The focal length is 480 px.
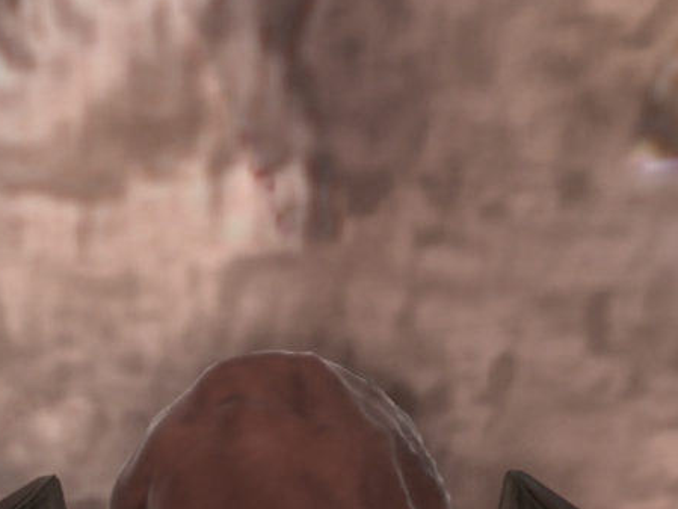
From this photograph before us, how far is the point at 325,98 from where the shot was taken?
91 mm

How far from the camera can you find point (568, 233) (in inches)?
3.76

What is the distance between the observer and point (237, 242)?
0.096 metres

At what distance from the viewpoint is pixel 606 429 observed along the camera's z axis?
4.00 inches

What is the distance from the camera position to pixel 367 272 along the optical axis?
9.8 cm

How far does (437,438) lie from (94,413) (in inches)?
2.89

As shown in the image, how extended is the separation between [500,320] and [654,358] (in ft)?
0.102

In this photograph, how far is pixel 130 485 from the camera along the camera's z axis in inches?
2.69

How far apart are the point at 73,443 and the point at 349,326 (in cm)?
6.6

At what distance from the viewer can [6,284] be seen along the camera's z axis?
9.3 cm

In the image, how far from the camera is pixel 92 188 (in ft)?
0.299

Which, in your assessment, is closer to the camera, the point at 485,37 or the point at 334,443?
the point at 334,443

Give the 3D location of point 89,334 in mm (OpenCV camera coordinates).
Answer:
(-52, 17, 96)

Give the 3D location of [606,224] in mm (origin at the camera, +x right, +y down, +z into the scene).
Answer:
(52, -6, 95)

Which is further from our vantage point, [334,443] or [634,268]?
[634,268]

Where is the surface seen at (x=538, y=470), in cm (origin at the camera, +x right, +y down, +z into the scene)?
(4.2, 4.6, 10.4)

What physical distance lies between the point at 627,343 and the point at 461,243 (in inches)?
1.53

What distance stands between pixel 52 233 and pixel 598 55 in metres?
0.108

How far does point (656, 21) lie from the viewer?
0.287ft
